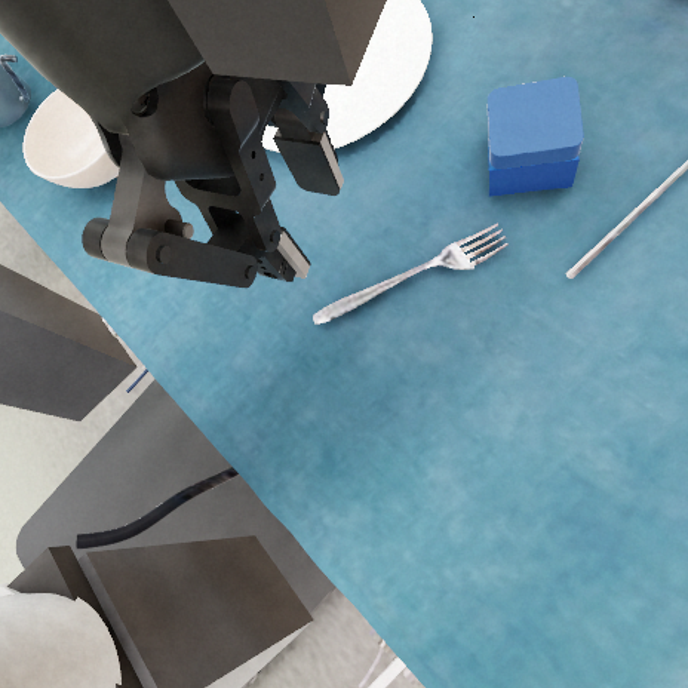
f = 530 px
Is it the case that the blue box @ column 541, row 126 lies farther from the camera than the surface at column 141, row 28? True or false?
True.
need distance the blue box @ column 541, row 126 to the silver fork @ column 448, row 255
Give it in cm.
11.1 cm.
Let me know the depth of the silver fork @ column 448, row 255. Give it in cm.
42.7 cm.
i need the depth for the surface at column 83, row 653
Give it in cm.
36.6 cm.
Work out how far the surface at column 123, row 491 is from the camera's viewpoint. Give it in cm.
106.1 cm.
